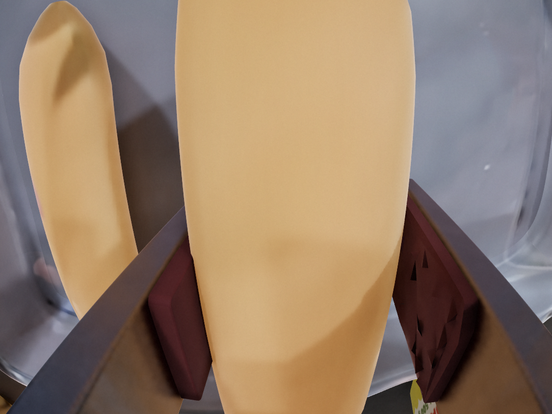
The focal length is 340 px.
- How far is the surface at column 547, row 375 from where the picture was taken?
(1) 0.02 meters (2) 0.01 meters
- 1
- In the actual world, the surface at column 42, row 139 is how far from the elongated pastry at column 335, row 121?
(1) 0.09 meters (2) 0.05 meters (3) 0.16 meters
- 1
- How much farther from the camera is the surface at column 75, row 3 than the surface at column 42, row 139?
(1) 0.04 meters (2) 0.09 meters (3) 0.02 meters (4) 0.06 meters
- 3
- At what distance from the camera does the elongated pastry at column 335, row 121 appear?
(1) 0.04 meters (2) 0.06 meters
- 1
- the camera and the surface at column 133, row 1 more than 0.06 meters apart?
(1) No (2) Yes
- 2
- What's the z-distance of the surface at column 166, row 99 from the camera?
(1) 0.12 meters (2) 0.08 meters
- 1
- Work out how far the surface at column 150, row 129 is from the camera's viewpoint.
(1) 0.13 meters (2) 0.04 meters (3) 0.23 meters (4) 0.07 meters
- 1
- Estimate the camera's range to the surface at column 393, row 343.
(1) 0.38 meters (2) 0.23 meters (3) 0.61 meters (4) 0.15 meters
- 4
